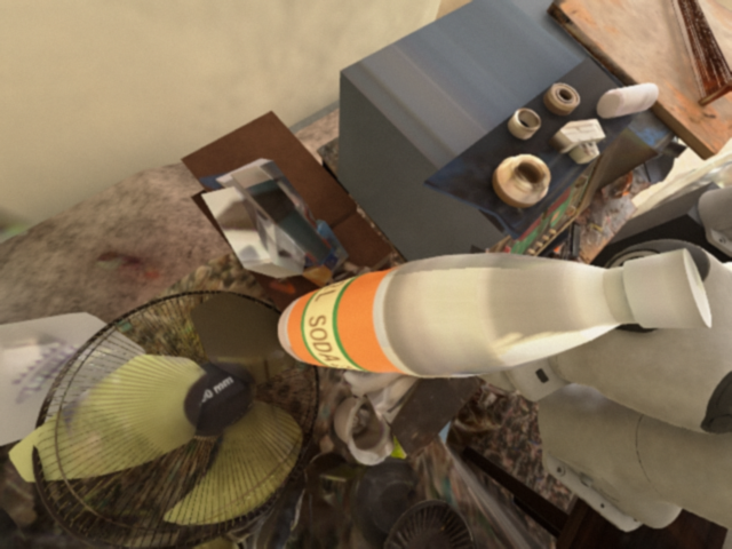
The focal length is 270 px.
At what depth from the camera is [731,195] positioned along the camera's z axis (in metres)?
0.574

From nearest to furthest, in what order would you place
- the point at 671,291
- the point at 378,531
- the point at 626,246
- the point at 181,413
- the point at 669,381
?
the point at 671,291
the point at 669,381
the point at 181,413
the point at 378,531
the point at 626,246

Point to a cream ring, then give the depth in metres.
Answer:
(524, 132), 0.281 metres

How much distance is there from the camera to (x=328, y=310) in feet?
0.952

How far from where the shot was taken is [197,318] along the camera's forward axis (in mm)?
541

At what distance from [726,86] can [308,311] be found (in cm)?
58.9

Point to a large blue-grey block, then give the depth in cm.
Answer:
(633,151), 36.7 cm

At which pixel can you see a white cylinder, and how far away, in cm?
(637, 101), 29.8 cm

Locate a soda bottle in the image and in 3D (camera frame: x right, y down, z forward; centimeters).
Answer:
[436, 325], at (4.5, 3.3, 17.6)

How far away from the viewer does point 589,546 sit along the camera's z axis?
48.4 cm

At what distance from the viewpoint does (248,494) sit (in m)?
0.460

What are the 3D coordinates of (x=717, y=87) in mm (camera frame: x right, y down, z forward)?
(446, -237, 346)

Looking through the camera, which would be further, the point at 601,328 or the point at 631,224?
the point at 631,224

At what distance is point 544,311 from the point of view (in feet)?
0.460

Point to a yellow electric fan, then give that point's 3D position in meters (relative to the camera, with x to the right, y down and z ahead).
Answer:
[117,429], at (-0.389, 0.242, 0.426)

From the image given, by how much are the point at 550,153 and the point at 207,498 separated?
2.274 ft

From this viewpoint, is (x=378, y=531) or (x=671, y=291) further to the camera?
(x=378, y=531)

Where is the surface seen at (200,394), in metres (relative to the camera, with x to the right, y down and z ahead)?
(-0.277, 0.201, 0.458)

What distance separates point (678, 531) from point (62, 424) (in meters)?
1.077

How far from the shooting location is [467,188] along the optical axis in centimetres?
26.0

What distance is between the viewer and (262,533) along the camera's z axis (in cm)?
50.6

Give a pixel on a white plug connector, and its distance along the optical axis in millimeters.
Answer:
(586, 141), 280 millimeters

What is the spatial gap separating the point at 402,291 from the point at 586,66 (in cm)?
39.7
